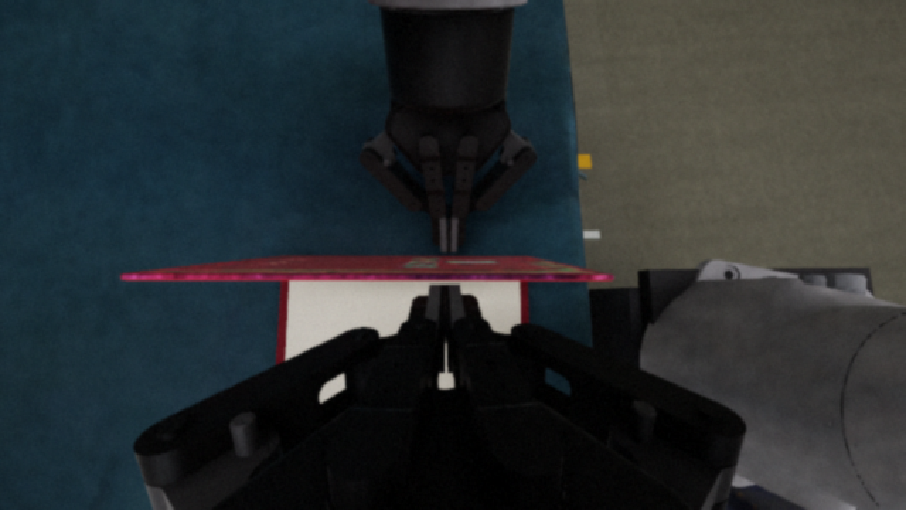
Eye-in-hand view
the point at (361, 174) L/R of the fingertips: Left.
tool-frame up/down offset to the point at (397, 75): 4.3 inches up.
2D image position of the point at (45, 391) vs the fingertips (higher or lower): Lower.
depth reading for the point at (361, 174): 12.7 inches.
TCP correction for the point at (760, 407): 7.3 inches right, then 3.0 inches down.
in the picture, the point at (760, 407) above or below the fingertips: Below.
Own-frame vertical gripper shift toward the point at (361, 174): Up.
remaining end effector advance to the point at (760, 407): 1.0 inches.
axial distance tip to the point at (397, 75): 2.9 inches.
